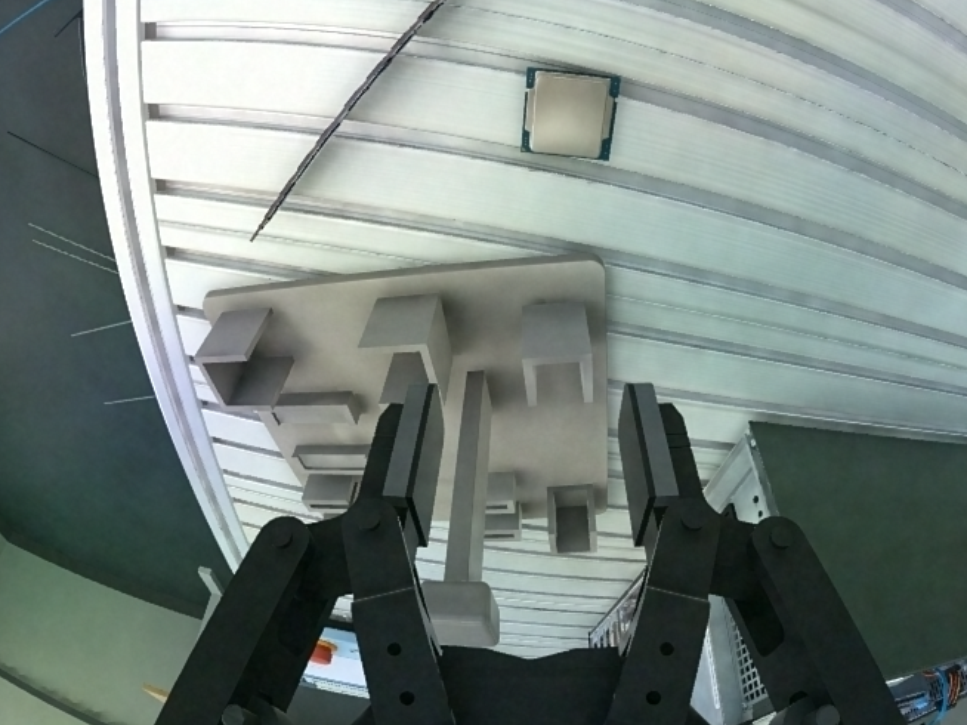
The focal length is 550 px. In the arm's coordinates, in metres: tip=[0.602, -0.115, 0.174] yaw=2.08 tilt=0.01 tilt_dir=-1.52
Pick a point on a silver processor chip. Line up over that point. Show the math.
Silver processor chip: pixel (578, 125)
Going straight down, the gripper lands at: (533, 206)
Gap right in the image ≈ 0.019 m
Gap up in the image ≈ 0.040 m
Image right, in the arm's axes = (cos(yaw), sin(yaw)) = (cos(2.08), sin(2.08)) = (-0.487, 0.873)
Image up, in the arm's axes = (-sin(yaw), cos(yaw)) = (-0.873, -0.487)
Move = gap right × image right + gap up × image up = 0.019 × (-0.487, 0.873) + 0.040 × (-0.873, -0.487) = (-0.044, -0.003) m
Goal = tip + move = (0.602, -0.115) + (-0.044, -0.003) = (0.558, -0.118) m
Distance to move = √((-0.044)² + (-0.003)²) = 0.044 m
Lined up before moving (within 0.02 m)? 0.044 ≥ 0.02, so no
